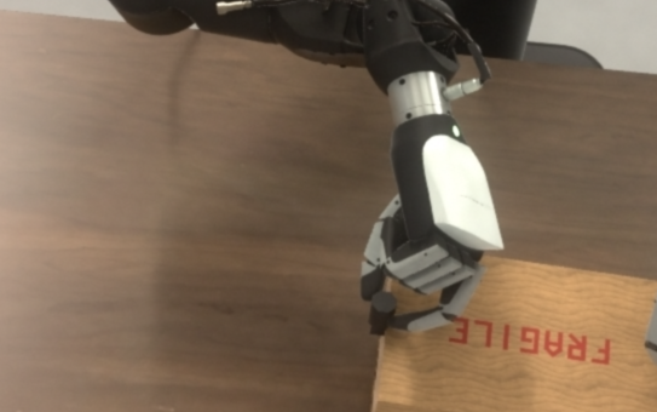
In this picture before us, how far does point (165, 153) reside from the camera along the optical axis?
2.112 m

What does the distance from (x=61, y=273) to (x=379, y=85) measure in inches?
14.72

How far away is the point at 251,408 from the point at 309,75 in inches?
14.68

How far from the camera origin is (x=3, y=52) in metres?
2.164

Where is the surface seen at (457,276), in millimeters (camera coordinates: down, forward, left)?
(55, 1769, -100)

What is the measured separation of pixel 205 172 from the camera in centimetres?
210.3

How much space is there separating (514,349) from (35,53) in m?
0.600

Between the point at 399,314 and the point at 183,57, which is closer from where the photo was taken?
the point at 399,314

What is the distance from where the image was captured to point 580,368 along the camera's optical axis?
1.826 metres

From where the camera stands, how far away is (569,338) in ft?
6.042

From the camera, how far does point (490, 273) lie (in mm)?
1871

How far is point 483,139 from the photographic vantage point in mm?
2154

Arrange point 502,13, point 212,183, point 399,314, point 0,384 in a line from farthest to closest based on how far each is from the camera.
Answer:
point 502,13, point 212,183, point 0,384, point 399,314

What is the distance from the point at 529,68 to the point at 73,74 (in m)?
0.437

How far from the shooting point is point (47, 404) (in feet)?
6.382

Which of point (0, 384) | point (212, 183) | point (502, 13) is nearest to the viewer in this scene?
point (0, 384)

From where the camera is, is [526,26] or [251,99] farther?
[526,26]

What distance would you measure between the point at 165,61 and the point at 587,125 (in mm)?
405

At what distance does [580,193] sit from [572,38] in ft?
3.716

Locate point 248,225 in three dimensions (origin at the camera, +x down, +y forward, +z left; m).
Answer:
(0.018, 2.072, 0.072)

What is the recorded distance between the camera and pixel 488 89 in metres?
2.190

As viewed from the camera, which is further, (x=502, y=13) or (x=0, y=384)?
(x=502, y=13)

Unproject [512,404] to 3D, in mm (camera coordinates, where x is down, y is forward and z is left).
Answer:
(156, 1801, -145)
